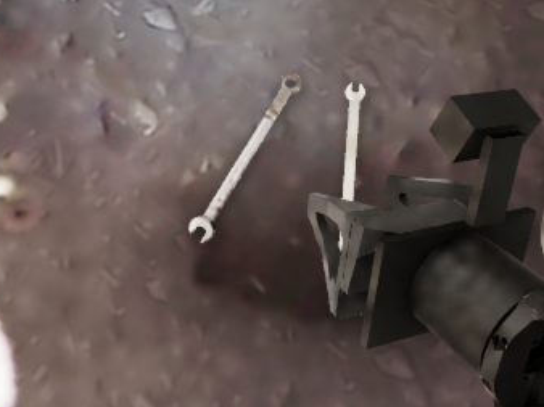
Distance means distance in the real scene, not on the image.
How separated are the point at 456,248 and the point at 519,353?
6.1 centimetres

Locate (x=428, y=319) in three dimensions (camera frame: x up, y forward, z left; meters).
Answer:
(-0.058, 0.388, -0.080)

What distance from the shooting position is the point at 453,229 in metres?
0.39

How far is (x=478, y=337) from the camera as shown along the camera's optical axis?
0.36 m

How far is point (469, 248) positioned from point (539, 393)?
0.07 metres

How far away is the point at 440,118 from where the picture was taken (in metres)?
0.36

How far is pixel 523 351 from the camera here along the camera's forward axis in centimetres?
34.9

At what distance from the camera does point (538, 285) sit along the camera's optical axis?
358 millimetres

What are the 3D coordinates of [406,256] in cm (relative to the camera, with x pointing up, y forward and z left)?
(-2.6, 38.2, -6.8)

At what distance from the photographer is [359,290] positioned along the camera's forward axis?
1.353 feet

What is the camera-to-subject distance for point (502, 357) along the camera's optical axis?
1.126ft

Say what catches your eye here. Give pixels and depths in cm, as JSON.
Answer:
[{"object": "spanner", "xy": [242, 161], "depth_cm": 58.0}]

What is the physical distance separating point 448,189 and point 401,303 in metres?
0.09

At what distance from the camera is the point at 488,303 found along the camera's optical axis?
357 millimetres
